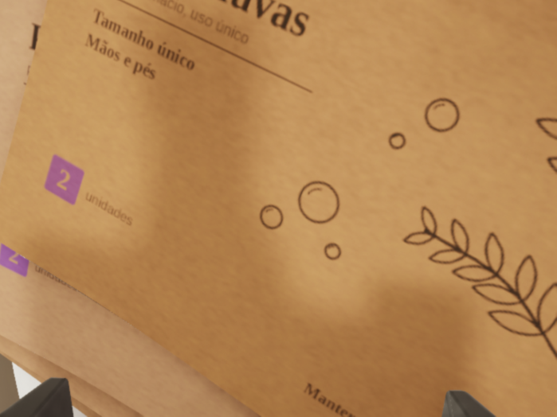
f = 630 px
Q: Is the arm lined up on the point at column 183, row 199, give or take 40mm?
(1) No (2) Yes
A: 2
Q: How would you describe where the point at column 87, row 153 is, relative to the fingers, on all three gripper axes?
(1) left 48mm; up 14mm; forward 78mm (2) right 48mm; up 14mm; forward 78mm
A: 1
Q: Advance the TCP 90mm along its approach direction: would it remain short of the point at column 183, row 199?
(1) No (2) Yes
A: 1
